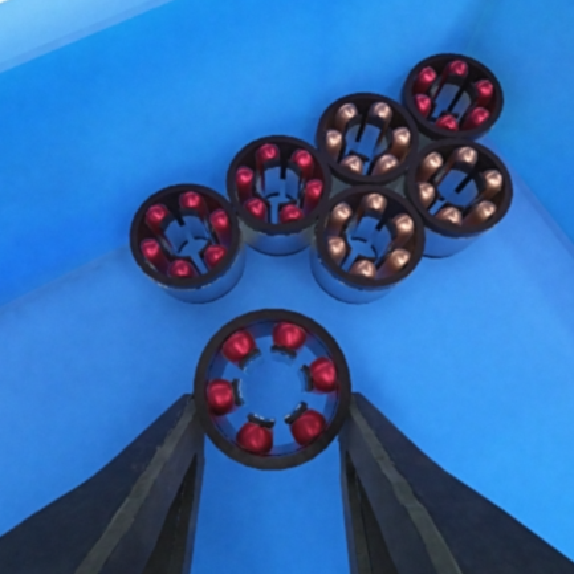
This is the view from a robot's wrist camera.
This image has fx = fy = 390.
<question>Can I get the width of the black rimmed cylinder at <231, 344>? (Unit: inches)</question>
<answer>1.4</answer>
<question>what is distance of the black rimmed cylinder at <231, 344> to the camera
(Unit: inches)</question>
<answer>3.4</answer>
